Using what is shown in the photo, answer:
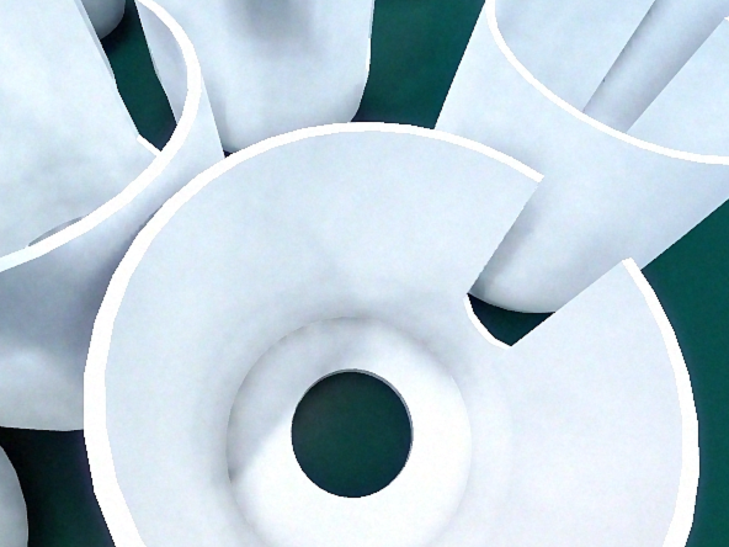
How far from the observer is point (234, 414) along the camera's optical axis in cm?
11.4

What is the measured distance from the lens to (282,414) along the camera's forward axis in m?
0.115

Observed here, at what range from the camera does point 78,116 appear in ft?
0.376

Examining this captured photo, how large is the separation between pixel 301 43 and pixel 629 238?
103 millimetres

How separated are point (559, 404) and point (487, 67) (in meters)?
0.074

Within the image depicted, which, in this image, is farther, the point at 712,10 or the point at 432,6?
the point at 432,6

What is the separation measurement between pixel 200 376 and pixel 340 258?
4.3cm

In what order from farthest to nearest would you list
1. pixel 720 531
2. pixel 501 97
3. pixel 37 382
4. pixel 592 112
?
pixel 592 112
pixel 720 531
pixel 501 97
pixel 37 382

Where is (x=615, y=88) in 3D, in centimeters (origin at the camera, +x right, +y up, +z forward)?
(8.7, 6.4, 14.7)

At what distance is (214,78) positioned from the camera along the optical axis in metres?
0.130

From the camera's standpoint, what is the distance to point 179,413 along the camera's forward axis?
3.20 inches

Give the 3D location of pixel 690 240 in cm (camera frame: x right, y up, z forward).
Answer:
(13.6, 1.3, 17.4)

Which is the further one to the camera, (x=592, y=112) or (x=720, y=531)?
(x=592, y=112)

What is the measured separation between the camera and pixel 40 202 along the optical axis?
12.9 centimetres

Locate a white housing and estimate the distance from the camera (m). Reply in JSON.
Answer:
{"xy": [293, 312], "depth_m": 0.124}

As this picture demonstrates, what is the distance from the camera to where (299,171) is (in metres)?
0.076

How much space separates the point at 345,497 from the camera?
0.110m

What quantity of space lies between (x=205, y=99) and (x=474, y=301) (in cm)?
10.5
